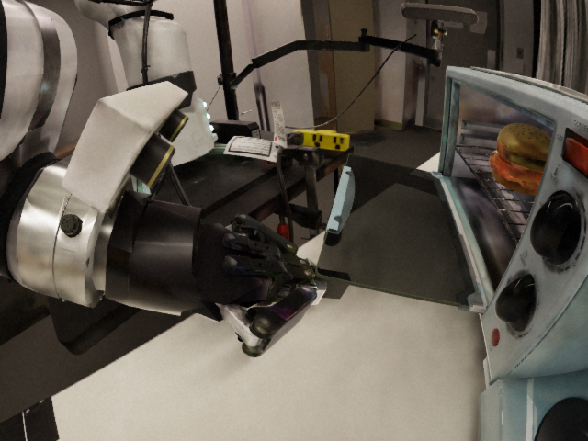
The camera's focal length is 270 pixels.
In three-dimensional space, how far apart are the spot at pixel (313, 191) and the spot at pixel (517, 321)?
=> That's roughly 36.1 centimetres.
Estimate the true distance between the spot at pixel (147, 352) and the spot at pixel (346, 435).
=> They're about 18.9 centimetres apart.
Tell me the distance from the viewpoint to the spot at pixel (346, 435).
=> Around 14.6 centimetres.
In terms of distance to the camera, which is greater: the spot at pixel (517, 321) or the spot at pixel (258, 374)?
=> the spot at pixel (258, 374)
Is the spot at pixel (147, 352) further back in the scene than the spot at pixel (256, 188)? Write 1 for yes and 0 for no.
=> 0
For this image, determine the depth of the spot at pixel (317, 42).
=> Somewhere near 58.0 centimetres.
